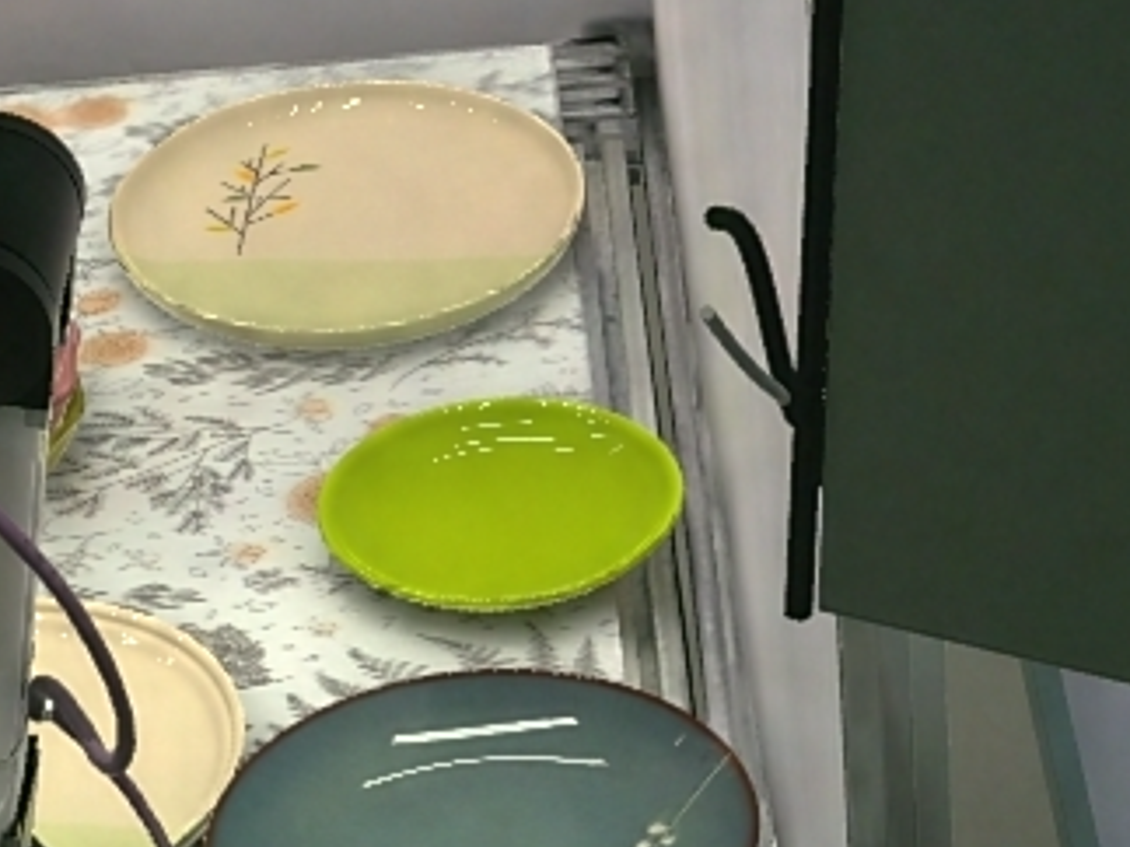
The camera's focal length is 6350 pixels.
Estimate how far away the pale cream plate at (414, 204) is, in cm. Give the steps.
True size ≈ 21.3 cm
Edge pixels: (108, 215), (580, 215)
Size in the image = 580 - 108 = 472 px
Depth = focal length * true size / size in the image = 6350 * 21.3 / 472 = 286.6 cm
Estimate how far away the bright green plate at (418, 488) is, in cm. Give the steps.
True size ≈ 15.0 cm
Edge pixels: (319, 520), (681, 487)
Size in the image = sqrt((681 - 319)^2 + (520 - 487)^2) = 364 px
Depth = focal length * true size / size in the image = 6350 * 15.0 / 364 = 261.7 cm
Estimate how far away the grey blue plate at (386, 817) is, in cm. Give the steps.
True size ≈ 21.3 cm
Edge pixels: (203, 840), (758, 840)
Size in the image = 758 - 203 = 555 px
Depth = focal length * true size / size in the image = 6350 * 21.3 / 555 = 243.7 cm
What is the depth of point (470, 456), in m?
2.680
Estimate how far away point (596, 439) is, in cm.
267.3
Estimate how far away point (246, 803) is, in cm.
246.5
